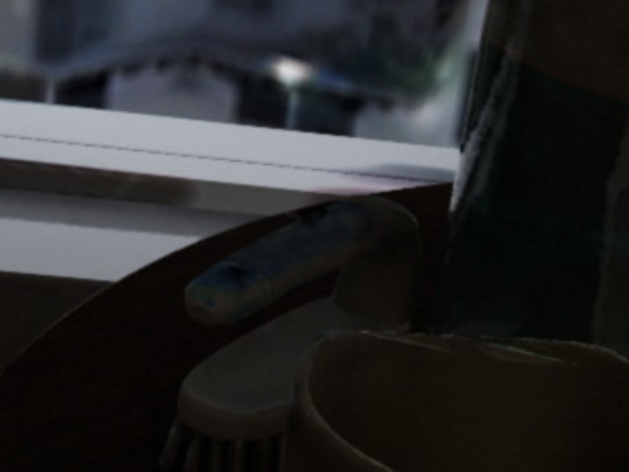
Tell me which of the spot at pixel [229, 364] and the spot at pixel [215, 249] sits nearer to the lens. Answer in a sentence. The spot at pixel [229, 364] is nearer the lens.
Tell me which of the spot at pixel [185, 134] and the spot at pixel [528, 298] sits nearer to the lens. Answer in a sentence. The spot at pixel [528, 298] is nearer the lens.
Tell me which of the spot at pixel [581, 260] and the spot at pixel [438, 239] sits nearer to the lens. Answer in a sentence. The spot at pixel [581, 260] is nearer the lens.
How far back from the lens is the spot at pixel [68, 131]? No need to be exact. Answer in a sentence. I'd estimate 124 cm.
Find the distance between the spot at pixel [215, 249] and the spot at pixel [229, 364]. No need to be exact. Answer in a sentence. It's about 15 cm.
